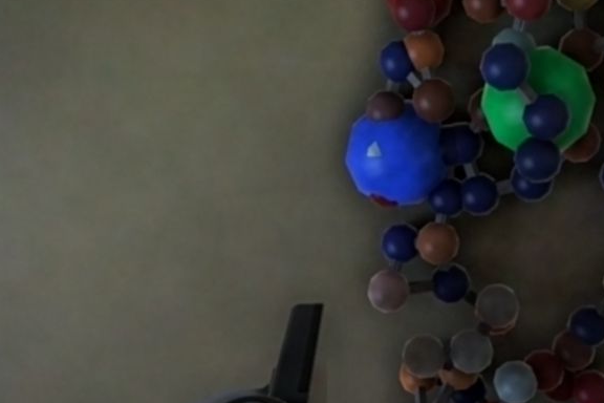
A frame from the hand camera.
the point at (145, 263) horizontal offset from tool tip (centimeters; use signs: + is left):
8
